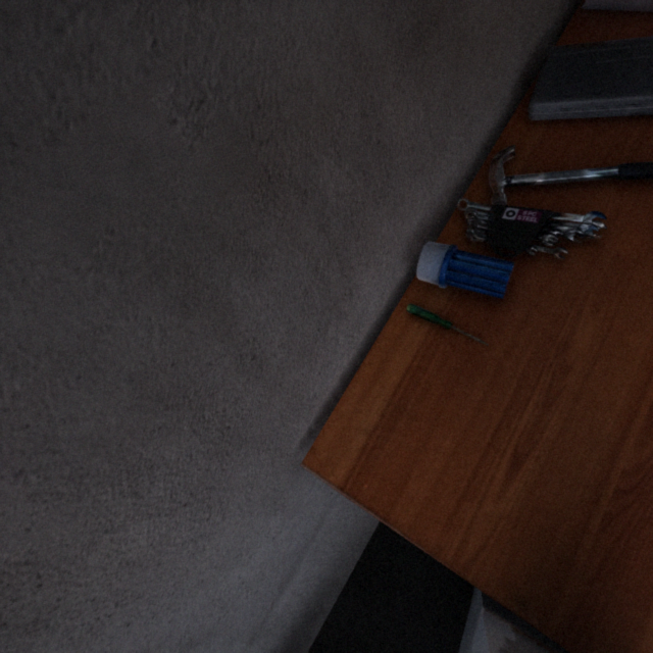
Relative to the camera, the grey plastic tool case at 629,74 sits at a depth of 24.7 in.
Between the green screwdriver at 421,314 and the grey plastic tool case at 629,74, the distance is 18.3 in.
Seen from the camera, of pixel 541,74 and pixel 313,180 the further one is pixel 541,74.
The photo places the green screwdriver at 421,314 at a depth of 23.5 in.
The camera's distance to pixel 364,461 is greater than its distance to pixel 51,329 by 11.4 in.
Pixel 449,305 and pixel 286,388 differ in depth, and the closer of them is pixel 286,388.
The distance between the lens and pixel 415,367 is 22.9 in.
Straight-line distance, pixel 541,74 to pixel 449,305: 16.2 in.
